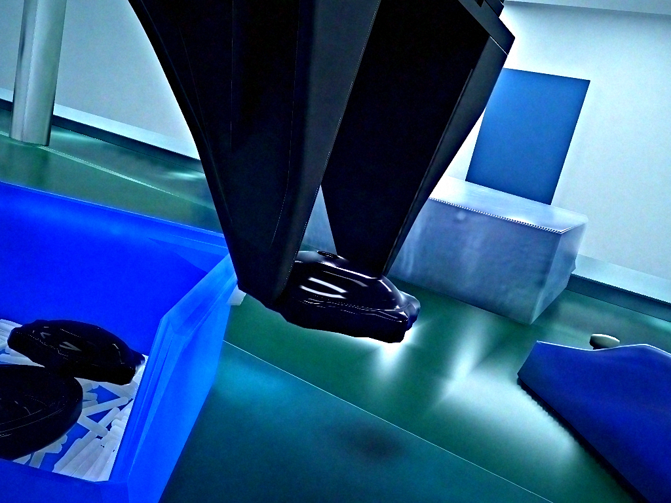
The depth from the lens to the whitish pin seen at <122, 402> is 20.0 cm.
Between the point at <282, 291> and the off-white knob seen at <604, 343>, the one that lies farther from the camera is the off-white knob seen at <604, 343>.
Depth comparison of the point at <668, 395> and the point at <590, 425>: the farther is the point at <668, 395>.
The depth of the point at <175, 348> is 12.2 cm.
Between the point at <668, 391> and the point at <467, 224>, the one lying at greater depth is the point at <467, 224>.
